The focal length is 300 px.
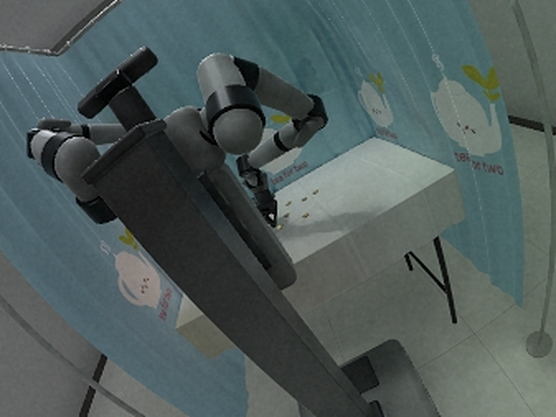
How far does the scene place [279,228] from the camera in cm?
104.4

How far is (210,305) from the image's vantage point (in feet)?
1.444

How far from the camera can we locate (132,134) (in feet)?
1.100

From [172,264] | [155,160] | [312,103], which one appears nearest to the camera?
[155,160]

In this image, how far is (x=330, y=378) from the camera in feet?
1.772

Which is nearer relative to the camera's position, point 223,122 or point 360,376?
point 223,122

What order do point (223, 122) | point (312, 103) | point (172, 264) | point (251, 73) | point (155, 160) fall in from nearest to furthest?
point (155, 160) < point (172, 264) < point (223, 122) < point (251, 73) < point (312, 103)

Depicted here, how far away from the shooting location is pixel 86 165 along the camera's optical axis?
1.375 ft

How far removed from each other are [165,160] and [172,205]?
5.9cm

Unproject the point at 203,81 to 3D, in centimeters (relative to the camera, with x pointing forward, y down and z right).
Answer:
(51.6, -23.7, -13.4)

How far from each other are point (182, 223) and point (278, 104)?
0.373 m

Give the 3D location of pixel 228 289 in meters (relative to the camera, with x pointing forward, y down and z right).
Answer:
(0.433, 0.119, -0.074)

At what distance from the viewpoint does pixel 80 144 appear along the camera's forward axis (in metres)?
0.412

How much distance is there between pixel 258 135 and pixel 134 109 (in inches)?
8.84

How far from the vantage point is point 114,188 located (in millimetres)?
359

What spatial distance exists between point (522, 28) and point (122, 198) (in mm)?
756

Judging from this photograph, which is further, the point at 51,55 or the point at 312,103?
the point at 51,55

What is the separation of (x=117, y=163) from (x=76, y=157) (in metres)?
0.129

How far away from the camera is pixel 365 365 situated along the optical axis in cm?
98.8

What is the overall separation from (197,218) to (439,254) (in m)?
0.891

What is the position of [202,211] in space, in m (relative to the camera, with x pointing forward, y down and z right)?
(0.396, 0.003, -0.101)

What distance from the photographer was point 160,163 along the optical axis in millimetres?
358

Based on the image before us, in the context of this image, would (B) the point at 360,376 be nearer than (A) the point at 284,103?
No
